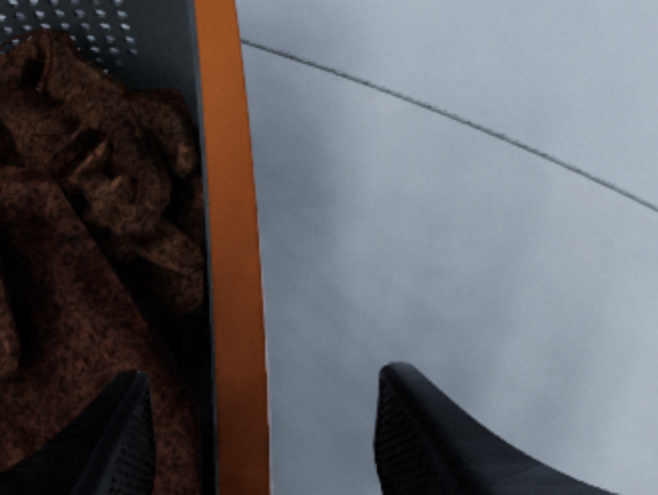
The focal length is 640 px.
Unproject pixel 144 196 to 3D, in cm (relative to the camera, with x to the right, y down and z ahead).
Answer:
(-7.2, -2.0, 24.0)

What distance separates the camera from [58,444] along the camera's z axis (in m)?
0.084

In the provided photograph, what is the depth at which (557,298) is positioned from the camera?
1.107 feet

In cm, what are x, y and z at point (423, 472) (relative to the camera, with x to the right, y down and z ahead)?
(1.6, 3.6, 9.7)

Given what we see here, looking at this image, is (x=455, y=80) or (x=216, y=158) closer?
(x=216, y=158)

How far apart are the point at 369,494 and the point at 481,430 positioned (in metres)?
0.226

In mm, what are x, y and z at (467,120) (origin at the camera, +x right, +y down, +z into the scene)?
(82, -74, 364)

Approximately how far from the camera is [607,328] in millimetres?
335

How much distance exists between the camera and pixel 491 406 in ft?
1.041

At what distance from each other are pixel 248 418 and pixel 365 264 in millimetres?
219

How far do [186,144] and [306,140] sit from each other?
110 millimetres

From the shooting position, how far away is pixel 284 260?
33.0 cm

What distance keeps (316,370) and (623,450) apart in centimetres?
17.8

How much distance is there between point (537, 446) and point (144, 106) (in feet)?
0.836

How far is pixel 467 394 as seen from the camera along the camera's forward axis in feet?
1.044

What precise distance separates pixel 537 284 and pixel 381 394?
24.1cm

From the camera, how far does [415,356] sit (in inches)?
12.66

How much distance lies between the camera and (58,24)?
26.9cm

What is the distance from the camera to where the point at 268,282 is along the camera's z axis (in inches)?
12.82
